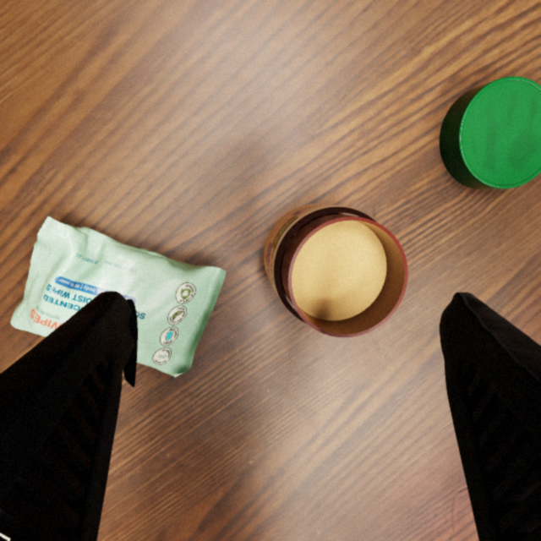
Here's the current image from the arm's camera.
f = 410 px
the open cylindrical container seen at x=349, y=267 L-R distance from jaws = Right by 39mm.
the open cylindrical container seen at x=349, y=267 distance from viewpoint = 217mm.
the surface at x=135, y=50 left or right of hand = Left.
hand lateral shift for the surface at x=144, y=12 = Left by 76mm.
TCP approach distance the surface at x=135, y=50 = 196mm.
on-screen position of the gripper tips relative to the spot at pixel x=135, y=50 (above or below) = Below.
